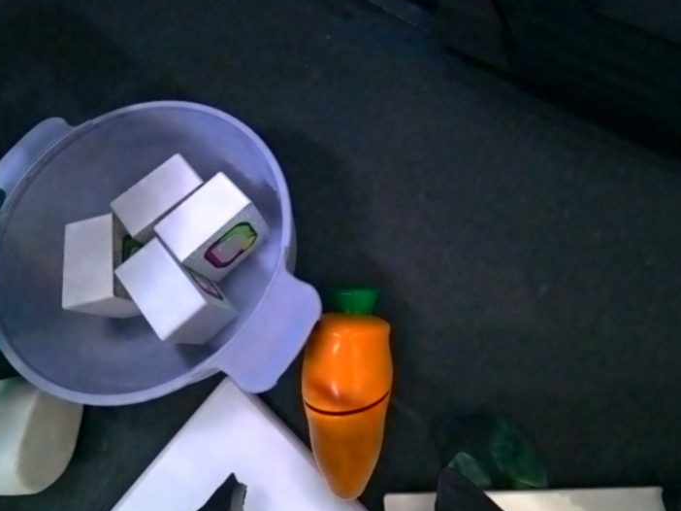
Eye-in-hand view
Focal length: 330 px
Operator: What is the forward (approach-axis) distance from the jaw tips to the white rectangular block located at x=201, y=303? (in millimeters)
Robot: Around 28 millimeters
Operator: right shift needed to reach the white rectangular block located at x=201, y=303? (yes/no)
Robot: No
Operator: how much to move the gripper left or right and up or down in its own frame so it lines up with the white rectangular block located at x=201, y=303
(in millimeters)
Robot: Left by 51 millimeters; up by 49 millimeters
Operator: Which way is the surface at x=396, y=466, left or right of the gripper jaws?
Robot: Right
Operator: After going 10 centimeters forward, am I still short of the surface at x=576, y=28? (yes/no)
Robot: No
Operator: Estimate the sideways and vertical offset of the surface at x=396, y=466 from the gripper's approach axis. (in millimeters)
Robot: Right by 25 millimeters; down by 24 millimeters
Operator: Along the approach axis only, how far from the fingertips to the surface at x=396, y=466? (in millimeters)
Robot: Around 34 millimeters
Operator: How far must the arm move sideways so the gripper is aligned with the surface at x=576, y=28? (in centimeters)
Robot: Right by 11.2 centimeters
